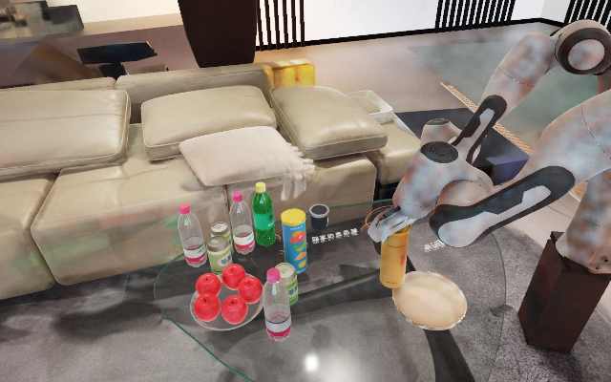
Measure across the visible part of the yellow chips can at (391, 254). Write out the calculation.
Actual span ≈ 6.5 cm
Edge pixels: (380, 254), (406, 256)
Span in pixels = sqrt((406 - 380)^2 + (256 - 254)^2) = 26 px
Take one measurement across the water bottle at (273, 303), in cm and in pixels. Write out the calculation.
Actual span ≈ 6.0 cm
Edge pixels: (263, 305), (289, 302)
Span in pixels = sqrt((289 - 263)^2 + (305 - 302)^2) = 26 px
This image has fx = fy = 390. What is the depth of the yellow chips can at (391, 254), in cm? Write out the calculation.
Distance = focal length * actual span / span in pixels = 390 * 6.5 / 26 = 97.5 cm
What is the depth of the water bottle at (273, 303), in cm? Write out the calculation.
Distance = focal length * actual span / span in pixels = 390 * 6.0 / 26 = 90.0 cm
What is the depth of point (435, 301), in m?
1.073
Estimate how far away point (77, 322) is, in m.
1.515
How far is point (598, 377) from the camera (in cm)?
127.4
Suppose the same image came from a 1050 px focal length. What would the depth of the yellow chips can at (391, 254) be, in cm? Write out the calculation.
Distance = focal length * actual span / span in pixels = 1050 * 6.5 / 26 = 262.5 cm
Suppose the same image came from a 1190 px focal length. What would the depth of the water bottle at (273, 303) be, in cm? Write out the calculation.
Distance = focal length * actual span / span in pixels = 1190 * 6.0 / 26 = 274.6 cm
